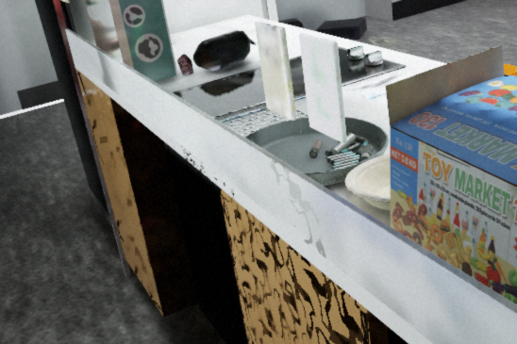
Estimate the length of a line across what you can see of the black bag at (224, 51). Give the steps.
Real size ≈ 8.4 cm
Opposite edges: (219, 35), (229, 65)
Size in pixels = √((229 − 219)² + (65 − 35)²) = 32 px
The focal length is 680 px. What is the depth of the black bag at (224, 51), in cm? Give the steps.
Distance from the camera = focal length × real size / size in pixels = 680 × 8.4 / 32 = 178.5 cm
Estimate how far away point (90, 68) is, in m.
2.02
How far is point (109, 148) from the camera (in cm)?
212.7
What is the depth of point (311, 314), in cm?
101.0
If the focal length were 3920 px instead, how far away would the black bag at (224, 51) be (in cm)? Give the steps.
Distance from the camera = focal length × real size / size in pixels = 3920 × 8.4 / 32 = 1029.0 cm
